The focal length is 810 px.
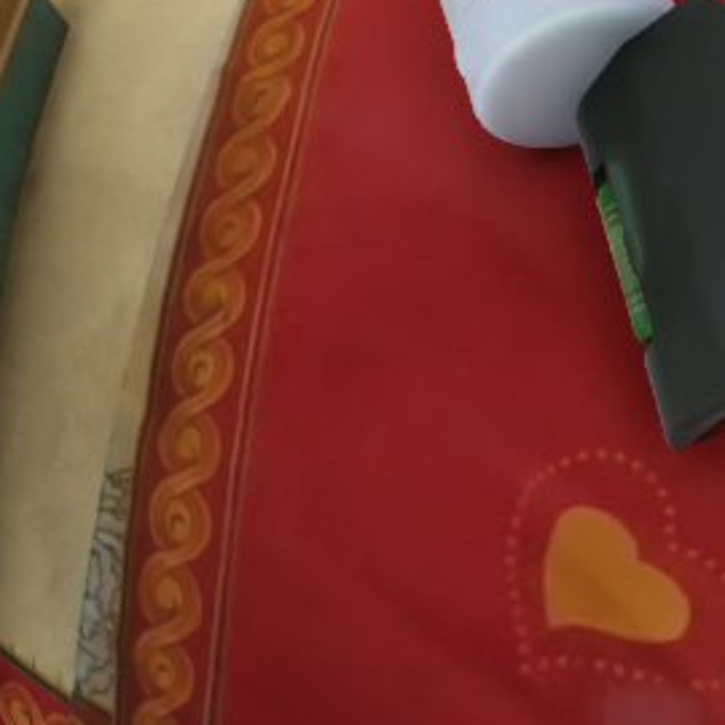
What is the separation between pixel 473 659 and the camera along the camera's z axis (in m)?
0.140

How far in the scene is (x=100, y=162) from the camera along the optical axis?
0.705 ft

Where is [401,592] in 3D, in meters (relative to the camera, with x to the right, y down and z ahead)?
(0.007, 0.043, 0.149)

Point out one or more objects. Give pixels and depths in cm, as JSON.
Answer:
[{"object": "dark curved block", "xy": [710, 165], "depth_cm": 10.7}]

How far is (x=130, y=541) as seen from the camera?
180 mm

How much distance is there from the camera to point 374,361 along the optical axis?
163 millimetres

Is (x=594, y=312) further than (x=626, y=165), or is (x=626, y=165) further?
(x=594, y=312)

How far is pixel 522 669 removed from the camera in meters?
0.136

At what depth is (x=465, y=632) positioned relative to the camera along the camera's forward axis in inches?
5.59

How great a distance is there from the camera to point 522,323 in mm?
151

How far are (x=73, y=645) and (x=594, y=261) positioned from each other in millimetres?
149

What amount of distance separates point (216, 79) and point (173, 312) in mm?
64

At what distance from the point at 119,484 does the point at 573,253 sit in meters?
0.115

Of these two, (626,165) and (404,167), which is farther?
(404,167)

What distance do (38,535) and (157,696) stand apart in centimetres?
5.3

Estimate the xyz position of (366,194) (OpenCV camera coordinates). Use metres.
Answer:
(0.000, -0.036, 0.173)

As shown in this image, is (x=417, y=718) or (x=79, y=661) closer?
(x=417, y=718)

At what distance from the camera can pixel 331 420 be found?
16.4cm
